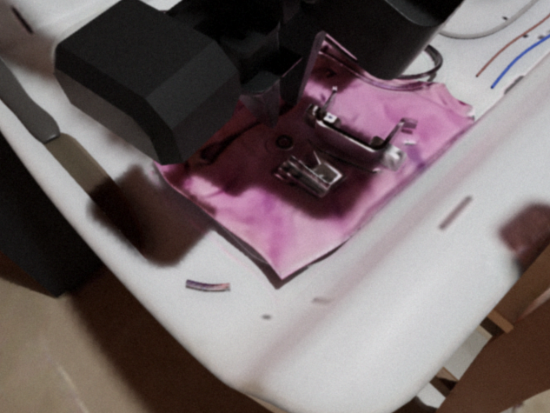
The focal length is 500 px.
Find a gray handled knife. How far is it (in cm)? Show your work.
Pixel: (3, 83)
Edges: (55, 158), (76, 139)
Size in pixels = √((76 − 55)² + (158 − 139)²) = 28 px
True size ≈ 1.7 cm
Depth = focal length × true size / size in pixels = 500 × 1.7 / 28 = 30.4 cm
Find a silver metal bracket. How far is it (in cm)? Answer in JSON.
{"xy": [367, 151], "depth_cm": 29.4}
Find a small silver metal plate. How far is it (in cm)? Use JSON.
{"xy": [326, 181], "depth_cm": 29.1}
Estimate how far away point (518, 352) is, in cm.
34.9
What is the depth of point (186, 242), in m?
0.274
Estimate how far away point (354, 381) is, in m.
0.195
